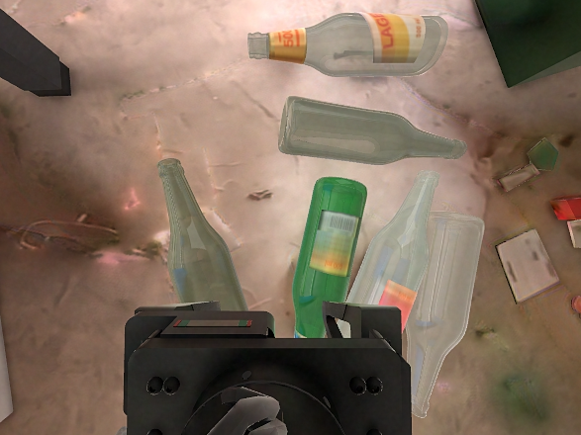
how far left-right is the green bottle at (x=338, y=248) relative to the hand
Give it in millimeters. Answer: Right: 78 mm
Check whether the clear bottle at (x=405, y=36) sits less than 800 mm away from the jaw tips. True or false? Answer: True
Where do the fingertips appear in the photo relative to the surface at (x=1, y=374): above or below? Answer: Above
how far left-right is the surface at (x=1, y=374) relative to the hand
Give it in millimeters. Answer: Left: 328 mm
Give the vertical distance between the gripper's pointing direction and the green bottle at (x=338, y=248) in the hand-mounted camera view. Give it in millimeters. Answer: Up: 42 mm
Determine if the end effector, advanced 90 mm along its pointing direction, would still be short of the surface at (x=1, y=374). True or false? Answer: False
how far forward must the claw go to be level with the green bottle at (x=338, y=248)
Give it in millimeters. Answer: 59 mm
